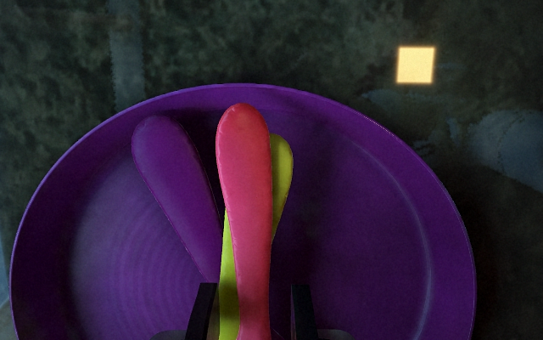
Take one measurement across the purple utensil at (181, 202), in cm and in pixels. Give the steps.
Actual size ≈ 2.1 cm
Opposite edges: (164, 213), (210, 186)
Apparent size = sqrt((210 - 164)^2 + (213 - 186)^2) = 53 px
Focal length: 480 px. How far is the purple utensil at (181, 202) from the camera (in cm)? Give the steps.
Distance = focal length * actual size / apparent size = 480 * 2.1 / 53 = 19.0 cm
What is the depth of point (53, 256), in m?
0.20
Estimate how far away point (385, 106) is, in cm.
19.3
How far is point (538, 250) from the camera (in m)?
0.21
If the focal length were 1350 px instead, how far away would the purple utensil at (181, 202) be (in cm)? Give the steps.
Distance = focal length * actual size / apparent size = 1350 * 2.1 / 53 = 53.5 cm
